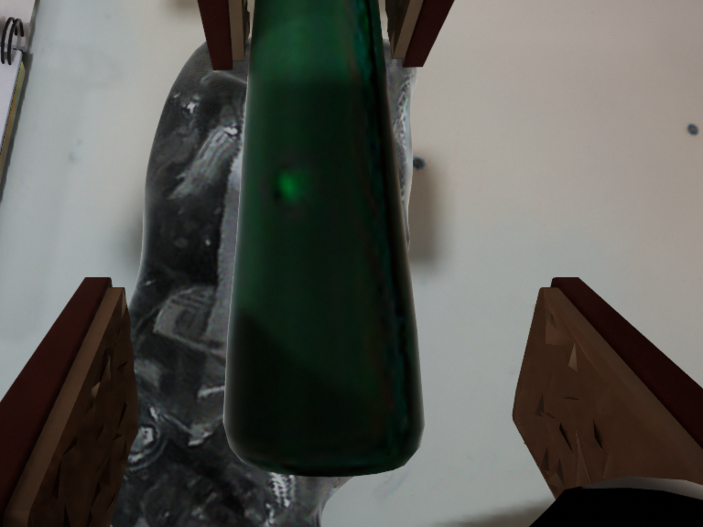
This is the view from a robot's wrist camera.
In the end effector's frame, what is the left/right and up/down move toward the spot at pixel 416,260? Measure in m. Right: 0.083 m, then down: 0.113 m
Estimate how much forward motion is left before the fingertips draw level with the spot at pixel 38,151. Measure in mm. 262 mm
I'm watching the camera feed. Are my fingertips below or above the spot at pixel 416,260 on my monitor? Below
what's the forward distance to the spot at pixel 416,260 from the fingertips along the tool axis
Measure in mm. 264 mm
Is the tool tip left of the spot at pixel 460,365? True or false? True
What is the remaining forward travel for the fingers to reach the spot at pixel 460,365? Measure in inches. 9.0 in
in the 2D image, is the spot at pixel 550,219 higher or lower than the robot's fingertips Higher
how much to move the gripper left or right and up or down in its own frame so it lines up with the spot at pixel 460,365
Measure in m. Right: 0.107 m, then down: 0.164 m
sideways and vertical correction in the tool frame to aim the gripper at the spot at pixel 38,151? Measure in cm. Left: 13.1 cm, then down: 4.6 cm
